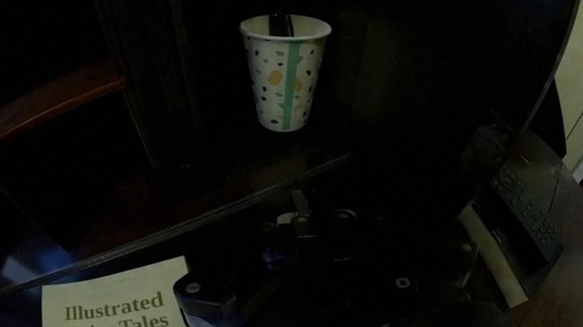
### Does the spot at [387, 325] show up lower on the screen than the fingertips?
Yes.

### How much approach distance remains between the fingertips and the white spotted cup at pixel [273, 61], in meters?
Close to 0.073 meters.

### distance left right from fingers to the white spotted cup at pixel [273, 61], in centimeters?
Something like 1.6 centimeters to the left.

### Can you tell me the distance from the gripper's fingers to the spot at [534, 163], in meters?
The spot at [534, 163] is 0.416 meters away.

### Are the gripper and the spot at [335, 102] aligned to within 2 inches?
No.

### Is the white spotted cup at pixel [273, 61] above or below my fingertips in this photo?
In the photo, the white spotted cup at pixel [273, 61] is above the fingertips.

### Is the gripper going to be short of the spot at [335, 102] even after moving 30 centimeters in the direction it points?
No.

